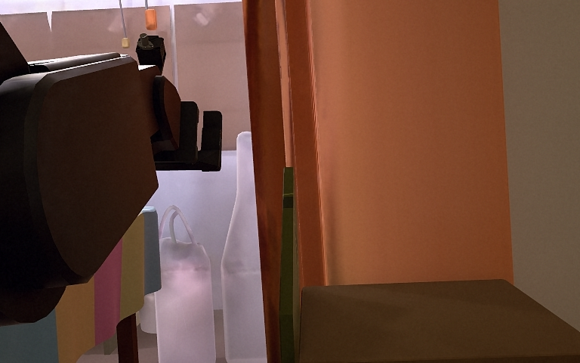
<question>The surface at x=500, y=333 further away than the surface at x=161, y=114? Return a boolean.</question>
<answer>False</answer>
<question>Range to the surface at x=1, y=197?</question>
<answer>Depth: 7.4 in.</answer>
<question>Please tell me whether the dark green box at x=291, y=286 or the surface at x=50, y=156 is farther from the camera.</question>
<answer>The dark green box at x=291, y=286 is further.</answer>
